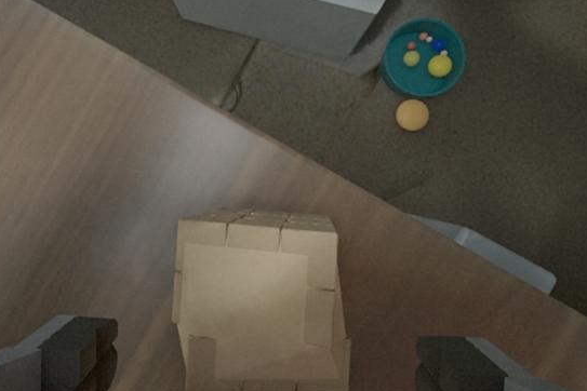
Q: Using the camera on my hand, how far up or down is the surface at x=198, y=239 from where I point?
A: up 2.3 centimeters
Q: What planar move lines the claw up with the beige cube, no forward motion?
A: left 0.5 centimeters, up 0.5 centimeters
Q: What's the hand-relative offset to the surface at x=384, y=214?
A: right 6.1 centimeters, up 2.3 centimeters, forward 8.1 centimeters
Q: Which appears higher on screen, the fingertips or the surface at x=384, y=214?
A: the surface at x=384, y=214
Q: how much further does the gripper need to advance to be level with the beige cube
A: 1.9 centimeters
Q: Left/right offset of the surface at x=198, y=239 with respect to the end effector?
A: left 2.2 centimeters
